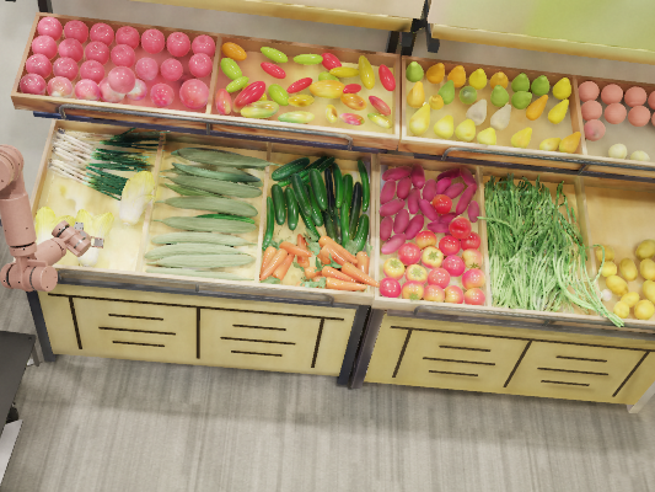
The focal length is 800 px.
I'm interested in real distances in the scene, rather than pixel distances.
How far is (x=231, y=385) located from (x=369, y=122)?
1.217m

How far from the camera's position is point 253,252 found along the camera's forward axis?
2778 mm

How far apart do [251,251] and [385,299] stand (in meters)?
0.496

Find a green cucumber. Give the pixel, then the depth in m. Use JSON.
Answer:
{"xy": [194, 201], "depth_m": 2.792}

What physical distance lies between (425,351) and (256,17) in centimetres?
133.5

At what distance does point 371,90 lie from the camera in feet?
8.658

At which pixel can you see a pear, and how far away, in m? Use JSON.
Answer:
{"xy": [423, 122], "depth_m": 2.507}

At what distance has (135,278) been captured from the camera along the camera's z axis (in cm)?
262.2

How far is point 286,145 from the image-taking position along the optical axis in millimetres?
2966

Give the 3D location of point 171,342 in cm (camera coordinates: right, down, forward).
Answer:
(-58.3, 36.0, 297.2)

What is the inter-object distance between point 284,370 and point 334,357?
221mm

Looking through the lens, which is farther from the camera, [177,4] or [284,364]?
[284,364]

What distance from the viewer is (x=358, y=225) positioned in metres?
2.846

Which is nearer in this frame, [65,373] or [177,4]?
[177,4]

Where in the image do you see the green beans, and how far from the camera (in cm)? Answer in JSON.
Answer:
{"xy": [510, 253], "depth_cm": 284.6}

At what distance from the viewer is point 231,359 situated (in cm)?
305.7

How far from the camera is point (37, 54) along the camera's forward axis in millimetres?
2460

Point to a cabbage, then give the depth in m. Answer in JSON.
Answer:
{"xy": [140, 197], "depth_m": 2.725}

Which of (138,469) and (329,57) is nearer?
(329,57)

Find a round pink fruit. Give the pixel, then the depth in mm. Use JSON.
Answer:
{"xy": [116, 76], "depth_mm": 2385}

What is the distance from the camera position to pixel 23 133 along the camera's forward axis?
309.8 centimetres

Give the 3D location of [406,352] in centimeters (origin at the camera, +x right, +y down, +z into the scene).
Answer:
(29.3, 39.6, 297.0)
